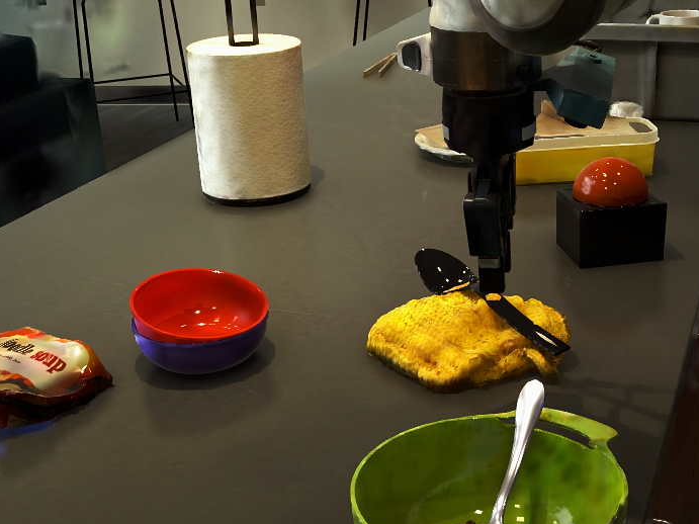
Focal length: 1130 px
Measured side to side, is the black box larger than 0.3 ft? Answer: Yep.
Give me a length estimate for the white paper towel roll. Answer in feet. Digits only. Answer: 0.8
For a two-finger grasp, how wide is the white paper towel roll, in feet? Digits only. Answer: 0.5
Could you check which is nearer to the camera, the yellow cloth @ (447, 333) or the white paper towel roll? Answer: yellow cloth
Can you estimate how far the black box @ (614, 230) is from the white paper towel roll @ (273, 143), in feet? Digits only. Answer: 1.7
